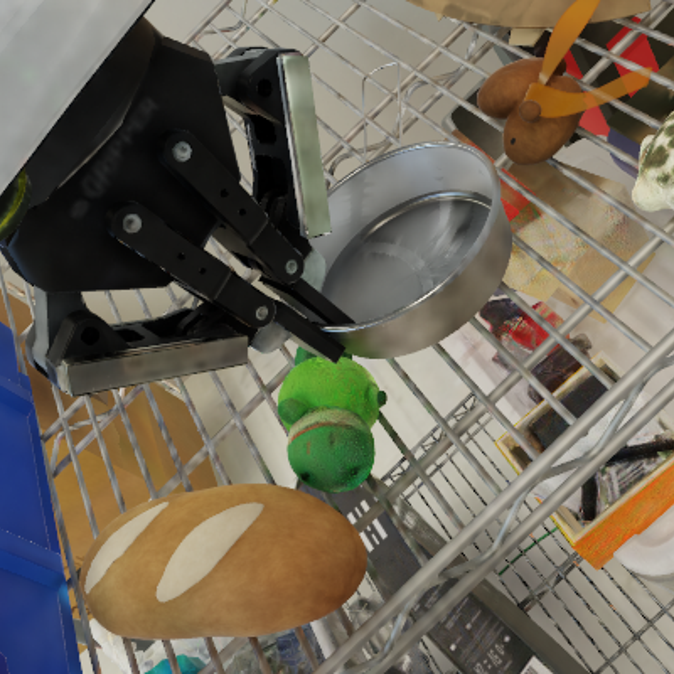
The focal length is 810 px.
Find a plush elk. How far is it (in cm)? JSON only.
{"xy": [526, 101], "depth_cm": 36.6}
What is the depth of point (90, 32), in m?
0.133
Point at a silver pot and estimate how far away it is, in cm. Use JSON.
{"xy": [433, 218], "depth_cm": 35.2}
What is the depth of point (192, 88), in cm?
23.8
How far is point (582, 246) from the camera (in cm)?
74.8
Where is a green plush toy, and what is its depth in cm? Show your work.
Pixel: (347, 411)
Endpoints: (278, 410), (370, 430)
Span in the image = √((370 − 278)² + (430 − 410)²) = 94 px
True span ≈ 4.0 cm
Depth = focal length × true span / span in the image = 810 × 4.0 / 94 = 34.5 cm
